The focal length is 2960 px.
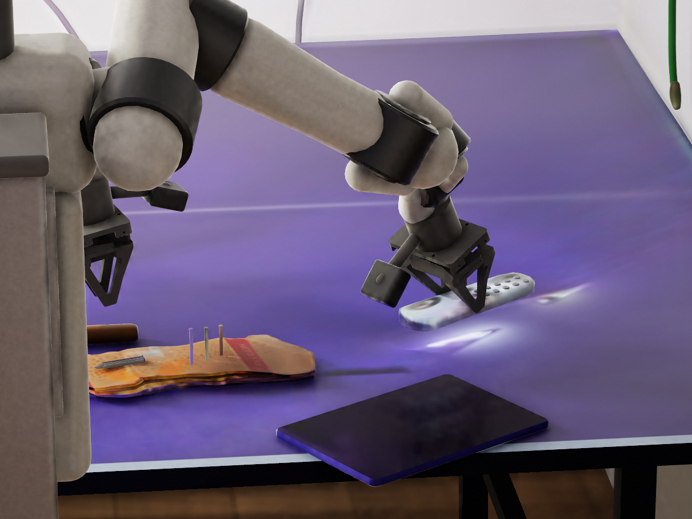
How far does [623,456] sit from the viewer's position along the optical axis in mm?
3119

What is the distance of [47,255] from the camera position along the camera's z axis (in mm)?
2538

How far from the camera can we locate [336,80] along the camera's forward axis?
280.6 centimetres

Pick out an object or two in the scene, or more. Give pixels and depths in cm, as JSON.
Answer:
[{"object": "white remote control", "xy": [499, 288], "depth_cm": 336.0}, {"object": "black tablet", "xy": [460, 412], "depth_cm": 317.3}]

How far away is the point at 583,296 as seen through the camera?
3.522 metres

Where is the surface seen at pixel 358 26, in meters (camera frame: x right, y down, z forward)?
(0.019, -0.360, 4.560)

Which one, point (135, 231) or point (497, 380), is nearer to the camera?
point (497, 380)

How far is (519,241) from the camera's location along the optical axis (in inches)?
145.65

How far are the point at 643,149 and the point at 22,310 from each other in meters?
1.651

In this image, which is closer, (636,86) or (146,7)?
(146,7)

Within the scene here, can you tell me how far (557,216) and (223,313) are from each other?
53.3cm

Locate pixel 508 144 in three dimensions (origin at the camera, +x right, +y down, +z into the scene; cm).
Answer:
(22.3, -15.8, 406.1)

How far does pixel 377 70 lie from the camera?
4.392 m

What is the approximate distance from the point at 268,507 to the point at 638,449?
167.2cm

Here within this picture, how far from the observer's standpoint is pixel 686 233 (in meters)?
3.725

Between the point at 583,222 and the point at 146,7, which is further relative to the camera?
the point at 583,222

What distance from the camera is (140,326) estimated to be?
3437mm

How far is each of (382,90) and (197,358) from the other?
3.537 ft
